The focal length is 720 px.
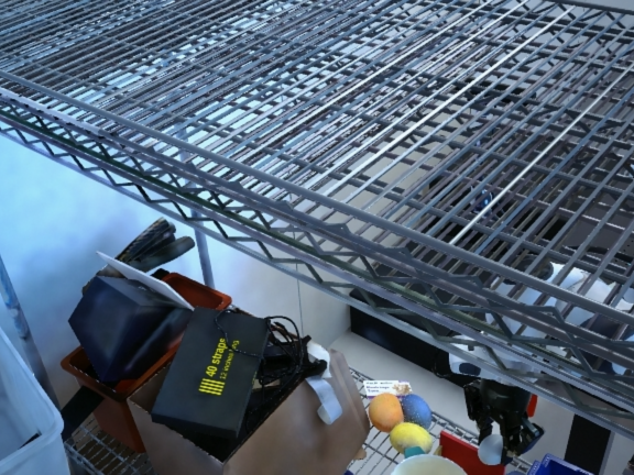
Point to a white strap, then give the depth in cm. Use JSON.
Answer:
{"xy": [326, 412], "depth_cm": 138.4}

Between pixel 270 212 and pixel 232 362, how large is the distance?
733 millimetres

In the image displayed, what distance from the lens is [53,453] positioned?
45.80 inches

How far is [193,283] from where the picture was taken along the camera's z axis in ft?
5.255

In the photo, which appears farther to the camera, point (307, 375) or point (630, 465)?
point (630, 465)

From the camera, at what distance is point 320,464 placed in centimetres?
138.0

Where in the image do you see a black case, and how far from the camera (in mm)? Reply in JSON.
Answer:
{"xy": [211, 386], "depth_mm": 1290}

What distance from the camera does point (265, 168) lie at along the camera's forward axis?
2.359ft

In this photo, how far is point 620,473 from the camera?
2225 mm

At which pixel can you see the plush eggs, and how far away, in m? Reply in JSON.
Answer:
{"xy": [396, 412], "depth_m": 1.480}

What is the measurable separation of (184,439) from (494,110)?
0.811 meters

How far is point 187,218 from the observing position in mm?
752

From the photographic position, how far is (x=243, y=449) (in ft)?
4.083

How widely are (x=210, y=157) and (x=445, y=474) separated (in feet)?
2.333

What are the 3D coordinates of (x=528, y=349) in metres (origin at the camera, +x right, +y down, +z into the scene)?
(0.155, 0.082, 0.539)

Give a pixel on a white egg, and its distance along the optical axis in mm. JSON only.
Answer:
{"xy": [491, 457], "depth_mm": 1145}

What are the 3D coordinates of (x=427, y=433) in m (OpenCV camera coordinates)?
(0.219, 0.390, 1.445)

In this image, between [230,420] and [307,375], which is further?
[307,375]

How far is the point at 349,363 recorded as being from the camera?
263.3 cm

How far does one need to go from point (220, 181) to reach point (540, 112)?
0.327 meters

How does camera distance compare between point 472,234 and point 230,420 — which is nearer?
point 472,234
